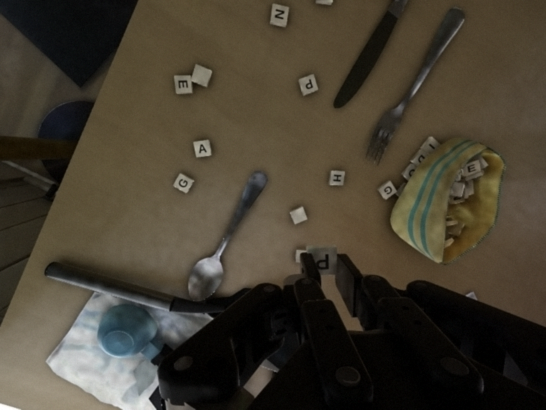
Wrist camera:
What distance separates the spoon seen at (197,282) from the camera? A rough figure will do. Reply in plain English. Along the camera's viewing axis, the spoon seen at (197,282) is 14 in out.
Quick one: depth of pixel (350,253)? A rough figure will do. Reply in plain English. Pixel (350,253) sits 15 in from the camera.
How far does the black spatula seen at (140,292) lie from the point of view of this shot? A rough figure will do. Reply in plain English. The camera's distance to the black spatula seen at (140,292) comes out to 13 in.
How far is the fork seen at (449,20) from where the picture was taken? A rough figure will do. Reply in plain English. From the look of it, the fork seen at (449,20) is 12 in from the camera.
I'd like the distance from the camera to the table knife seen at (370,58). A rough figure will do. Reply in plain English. The table knife seen at (370,58) appears at a camera distance of 12 in.
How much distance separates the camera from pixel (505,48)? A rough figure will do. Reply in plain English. The depth of pixel (505,48) is 13 in.
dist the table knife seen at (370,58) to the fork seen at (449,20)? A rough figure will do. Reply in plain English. Straight-line distance, the table knife seen at (370,58) to the fork seen at (449,20): 4 in.
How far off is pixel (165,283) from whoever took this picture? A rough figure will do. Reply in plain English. From where the picture was taken, pixel (165,283) is about 14 in away.
